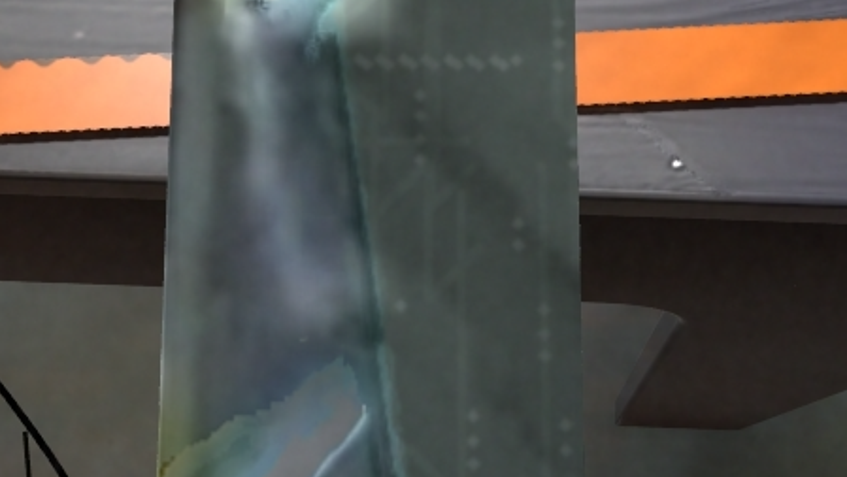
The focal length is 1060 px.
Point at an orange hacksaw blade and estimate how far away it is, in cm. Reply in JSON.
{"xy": [736, 74], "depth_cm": 21.6}
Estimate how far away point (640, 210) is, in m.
0.222
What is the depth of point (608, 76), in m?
0.216
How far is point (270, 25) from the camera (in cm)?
11.9
